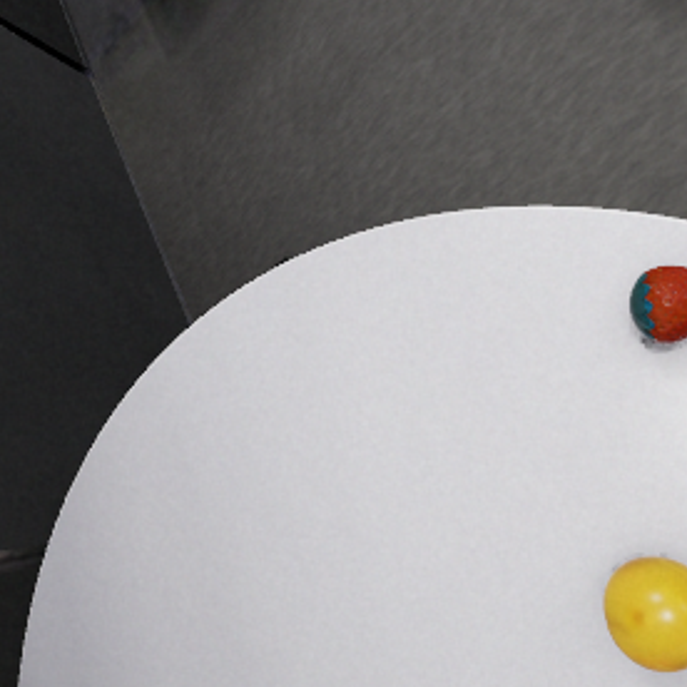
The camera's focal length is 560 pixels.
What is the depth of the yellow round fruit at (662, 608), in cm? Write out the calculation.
Real size ≈ 5.8 cm
Edges: (662, 557), (662, 671)
Apparent size = 671 - 557 = 114 px
Depth = focal length * real size / apparent size = 560 * 5.8 / 114 = 28.5 cm
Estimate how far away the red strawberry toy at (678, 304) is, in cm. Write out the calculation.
Real size ≈ 4.2 cm
Edges: (678, 266), (678, 342)
Apparent size = 342 - 266 = 76 px
Depth = focal length * real size / apparent size = 560 * 4.2 / 76 = 30.9 cm
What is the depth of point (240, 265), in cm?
150.4
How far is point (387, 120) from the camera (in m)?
1.32
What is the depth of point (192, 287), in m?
1.58
